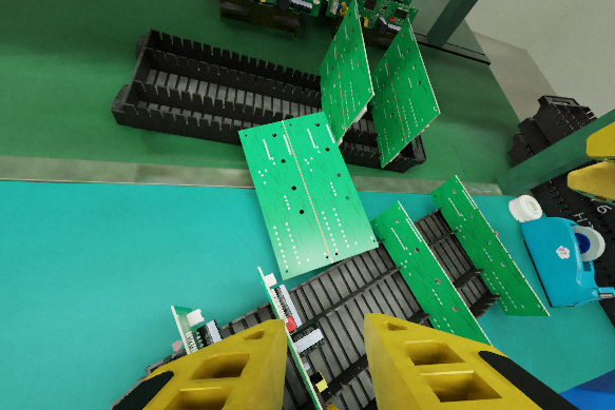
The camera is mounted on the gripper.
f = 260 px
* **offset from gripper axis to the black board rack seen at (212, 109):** left: 13.7 cm; up: 7.0 cm
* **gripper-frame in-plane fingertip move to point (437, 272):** right: 12.4 cm; down: 8.8 cm
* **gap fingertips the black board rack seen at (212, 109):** 34.4 cm
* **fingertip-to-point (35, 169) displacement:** left: 27.9 cm; up: 1.5 cm; forward: 19.5 cm
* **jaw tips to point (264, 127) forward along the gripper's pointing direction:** 27.9 cm
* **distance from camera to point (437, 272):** 27.0 cm
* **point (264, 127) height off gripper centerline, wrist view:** up: 4.9 cm
